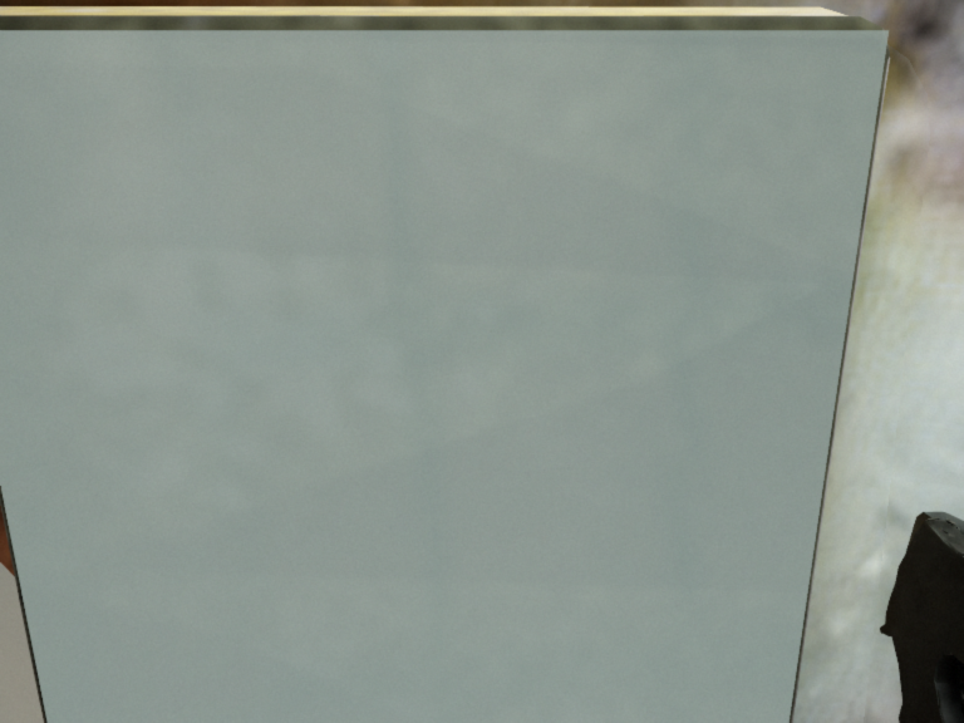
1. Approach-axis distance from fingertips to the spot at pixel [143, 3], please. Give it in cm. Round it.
3 cm forward.
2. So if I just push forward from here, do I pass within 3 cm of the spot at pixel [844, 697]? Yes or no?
no
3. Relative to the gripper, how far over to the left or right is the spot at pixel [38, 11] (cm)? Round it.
My estimate is 3 cm to the left.
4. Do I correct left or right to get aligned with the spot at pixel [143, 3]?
The answer is left.
